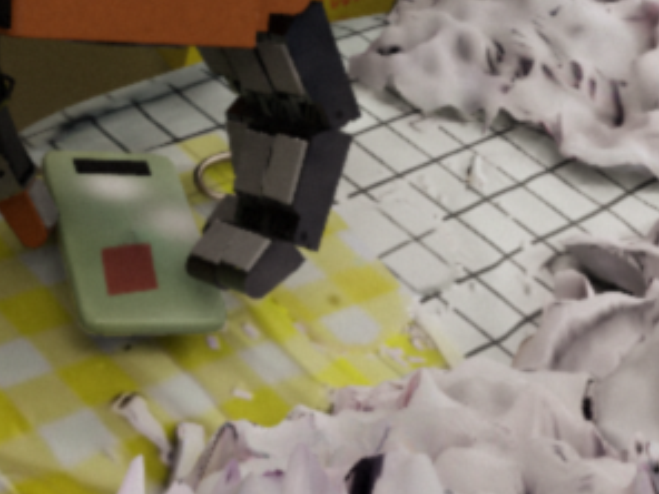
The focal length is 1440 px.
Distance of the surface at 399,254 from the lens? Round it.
35 in.
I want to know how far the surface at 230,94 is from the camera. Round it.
39 in.
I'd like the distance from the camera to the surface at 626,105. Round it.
42 in.
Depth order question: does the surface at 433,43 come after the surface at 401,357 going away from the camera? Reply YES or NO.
YES.
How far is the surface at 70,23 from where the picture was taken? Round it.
24 in.
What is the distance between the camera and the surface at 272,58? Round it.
28 in.
